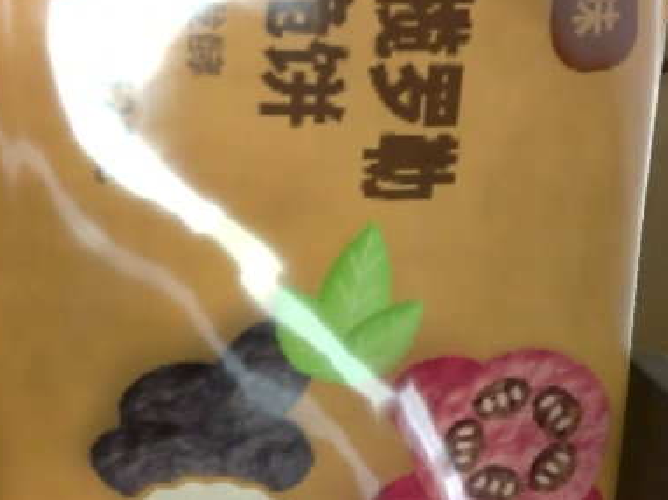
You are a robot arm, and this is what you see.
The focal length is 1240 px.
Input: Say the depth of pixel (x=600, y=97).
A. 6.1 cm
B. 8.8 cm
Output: B
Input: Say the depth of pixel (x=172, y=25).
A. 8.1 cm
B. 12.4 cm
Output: A
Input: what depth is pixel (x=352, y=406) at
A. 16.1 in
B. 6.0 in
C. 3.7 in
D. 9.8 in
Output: C
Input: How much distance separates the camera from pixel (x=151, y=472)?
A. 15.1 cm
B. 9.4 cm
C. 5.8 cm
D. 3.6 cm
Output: B
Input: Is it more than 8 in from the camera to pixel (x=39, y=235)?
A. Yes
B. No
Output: B
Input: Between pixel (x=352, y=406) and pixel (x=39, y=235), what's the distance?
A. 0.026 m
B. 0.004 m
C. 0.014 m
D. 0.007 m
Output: A
